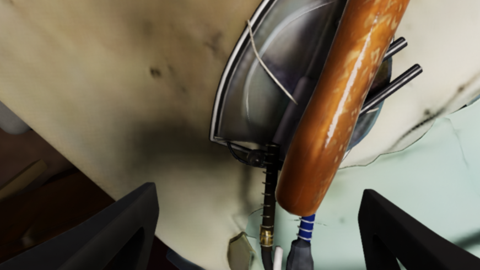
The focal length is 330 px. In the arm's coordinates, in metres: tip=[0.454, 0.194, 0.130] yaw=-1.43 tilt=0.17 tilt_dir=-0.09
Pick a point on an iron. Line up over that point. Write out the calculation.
Iron: at (285, 76)
Going straight down, the gripper lands at: (253, 96)
Gap right in the picture ≈ 0.022 m
Gap up in the picture ≈ 0.015 m
Picture right, in the arm's axes = (cos(yaw), sin(yaw)) = (cos(-1.43), sin(-1.43)) = (0.140, -0.990)
Picture up, in the arm's axes = (-sin(yaw), cos(yaw)) = (0.990, 0.140)
Move = gap right × picture right + gap up × picture up = 0.022 × (0.140, -0.990) + 0.015 × (0.990, 0.140) = (0.018, -0.020) m
New position = tip + move = (0.454, 0.194) + (0.018, -0.020) = (0.472, 0.174) m
Length of the move = √(0.018² + (-0.020)²) = 0.027 m
Lined up before the move (within 0.02 m)? 0.027 ≥ 0.02, so no
